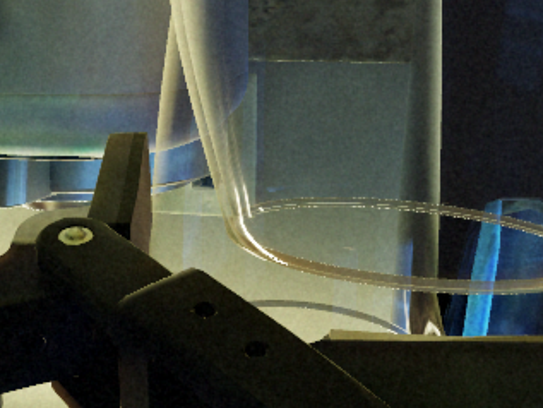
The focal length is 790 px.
If you stretched a string from the spot at column 57, row 314 straight to the spot at column 211, row 336, how long would it be?

I get 3.3 centimetres.

distance from camera to the spot at column 211, row 336?

About 8.8 centimetres from the camera.

The spot at column 249, row 360 is it farther from camera than the spot at column 57, row 314?

No.

So how far is the spot at column 144, row 160 from the spot at column 23, row 59?

Estimated: 16.6 centimetres.

Tell me the distance from the camera to the spot at column 35, row 26.

Approximately 28.9 centimetres.

Which lies at the greater depth: the spot at column 23, row 59 or the spot at column 144, row 160?

Probably the spot at column 23, row 59.

Where along the depth axis is the spot at column 451, row 323, counting from the camera?

The camera is 41.5 centimetres from the spot at column 451, row 323.

Please estimate how far the spot at column 451, row 323 lies from the spot at column 249, row 360.

34.6 centimetres

